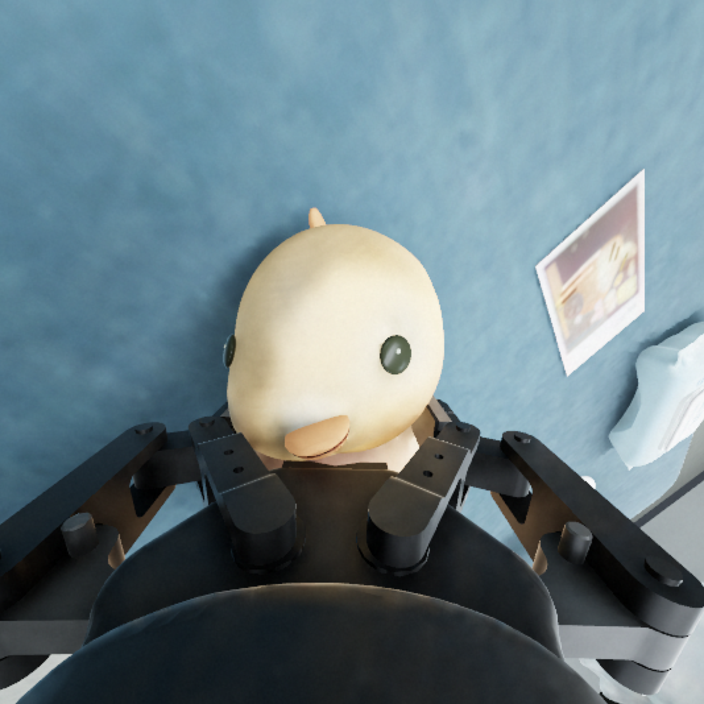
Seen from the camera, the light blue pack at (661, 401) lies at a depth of 12.1 in.
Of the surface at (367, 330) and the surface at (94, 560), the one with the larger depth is the surface at (367, 330).
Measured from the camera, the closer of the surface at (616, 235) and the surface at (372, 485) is the surface at (372, 485).
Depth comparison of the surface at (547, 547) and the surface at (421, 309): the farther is the surface at (421, 309).
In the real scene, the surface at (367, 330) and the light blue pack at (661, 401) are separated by 15.3 in, point to point.
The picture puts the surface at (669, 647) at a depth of 2.0 in.
